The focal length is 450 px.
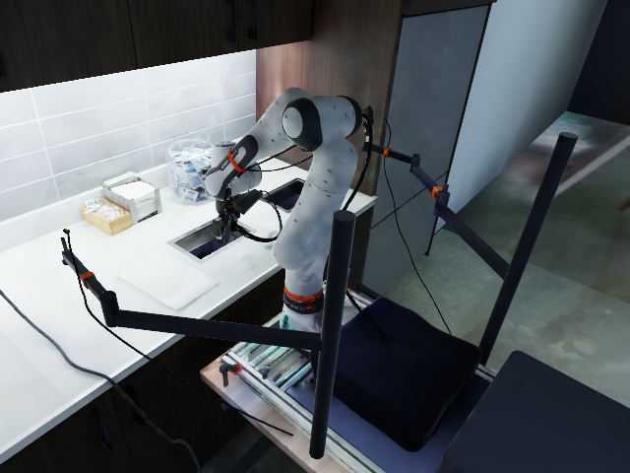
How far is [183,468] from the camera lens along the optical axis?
5.307 ft

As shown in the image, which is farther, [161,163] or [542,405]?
[161,163]

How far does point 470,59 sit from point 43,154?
6.717 feet

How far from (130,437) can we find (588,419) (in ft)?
3.956

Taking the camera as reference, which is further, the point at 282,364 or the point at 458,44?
the point at 458,44

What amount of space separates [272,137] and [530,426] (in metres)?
0.910

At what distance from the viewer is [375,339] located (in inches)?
48.70

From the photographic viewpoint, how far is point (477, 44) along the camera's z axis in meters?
2.383

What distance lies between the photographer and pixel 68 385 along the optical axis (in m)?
1.115

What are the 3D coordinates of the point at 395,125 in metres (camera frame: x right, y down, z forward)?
(0.351, -0.484, 1.960)

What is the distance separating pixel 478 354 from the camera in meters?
1.215

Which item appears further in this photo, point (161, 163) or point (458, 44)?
point (458, 44)

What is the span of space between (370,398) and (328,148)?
2.014 ft

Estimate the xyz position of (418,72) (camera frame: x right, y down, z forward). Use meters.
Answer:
(0.450, -0.711, 1.945)

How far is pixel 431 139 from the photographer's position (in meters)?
2.374

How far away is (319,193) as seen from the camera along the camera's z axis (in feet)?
3.582

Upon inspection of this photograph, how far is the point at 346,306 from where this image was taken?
1529mm
